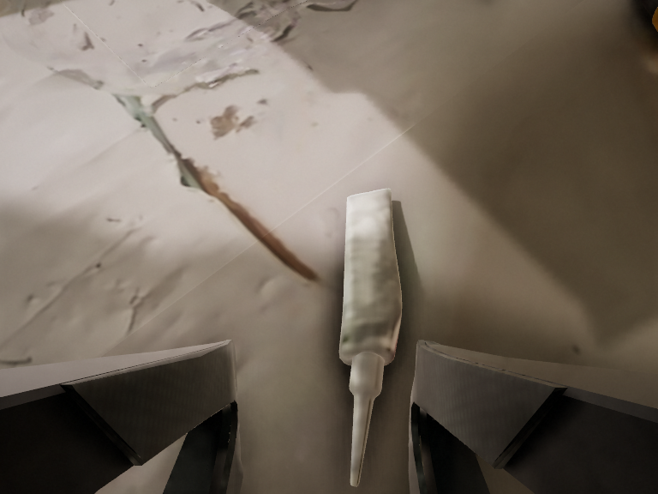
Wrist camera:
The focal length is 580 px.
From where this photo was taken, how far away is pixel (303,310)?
14.5 centimetres
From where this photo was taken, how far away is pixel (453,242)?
15.4 centimetres
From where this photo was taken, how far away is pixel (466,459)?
8.6 centimetres
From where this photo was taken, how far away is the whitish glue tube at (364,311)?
13.3 centimetres
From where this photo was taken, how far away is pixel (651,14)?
18.9 centimetres
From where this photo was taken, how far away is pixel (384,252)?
14.3 centimetres
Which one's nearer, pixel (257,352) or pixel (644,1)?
pixel (257,352)
